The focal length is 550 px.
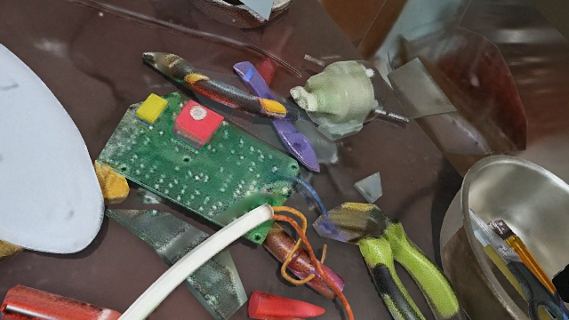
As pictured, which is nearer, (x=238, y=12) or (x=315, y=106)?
(x=315, y=106)

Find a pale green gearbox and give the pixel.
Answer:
[344,109]

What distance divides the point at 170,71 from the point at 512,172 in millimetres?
289

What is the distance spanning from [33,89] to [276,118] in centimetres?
16.9

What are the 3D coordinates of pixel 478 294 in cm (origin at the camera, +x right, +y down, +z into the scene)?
(13.0, 9.0, 36.6)

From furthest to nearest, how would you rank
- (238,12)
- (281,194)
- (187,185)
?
(238,12) > (281,194) > (187,185)

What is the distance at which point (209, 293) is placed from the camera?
31.6 cm

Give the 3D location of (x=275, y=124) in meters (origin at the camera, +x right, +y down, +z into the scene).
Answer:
(-0.007, -0.027, 0.416)

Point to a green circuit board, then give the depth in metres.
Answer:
(200, 146), 0.343 metres

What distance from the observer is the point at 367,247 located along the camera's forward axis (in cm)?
37.9

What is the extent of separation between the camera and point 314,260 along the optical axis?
0.335 meters

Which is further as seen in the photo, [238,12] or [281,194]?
[238,12]

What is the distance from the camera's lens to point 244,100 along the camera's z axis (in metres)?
0.393

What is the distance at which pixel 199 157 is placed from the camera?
344mm

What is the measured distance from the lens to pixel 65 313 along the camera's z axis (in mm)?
260

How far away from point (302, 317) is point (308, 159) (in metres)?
0.126

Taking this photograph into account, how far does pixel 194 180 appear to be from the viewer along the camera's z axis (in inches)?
13.06

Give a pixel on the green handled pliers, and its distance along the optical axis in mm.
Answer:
(372, 236), 382 mm

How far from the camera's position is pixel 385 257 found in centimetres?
37.3

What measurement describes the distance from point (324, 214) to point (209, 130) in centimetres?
9.9
